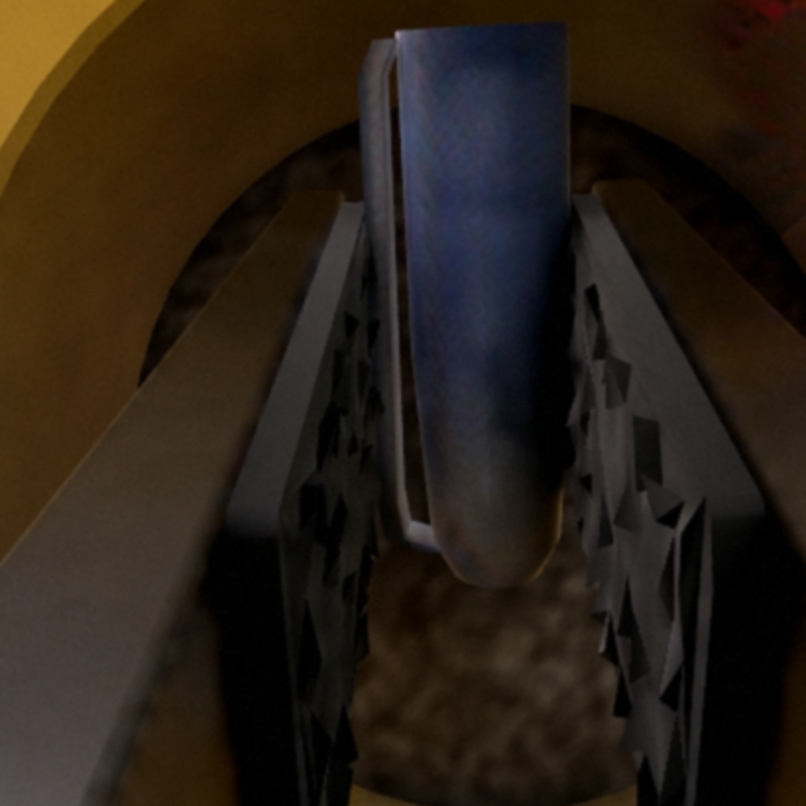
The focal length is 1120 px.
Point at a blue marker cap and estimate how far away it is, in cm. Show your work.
Location: (506, 508)
Edges: (463, 25), (467, 583)
Size in the image = sqrt((467 - 463)^2 + (583 - 25)^2) = 558 px
Physical size ≈ 4.2 cm
Depth = focal length * physical size / size in the image = 1120 * 4.2 / 558 = 8.4 cm
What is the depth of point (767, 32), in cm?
9.1
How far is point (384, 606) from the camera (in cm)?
11.7
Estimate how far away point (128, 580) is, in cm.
3.6
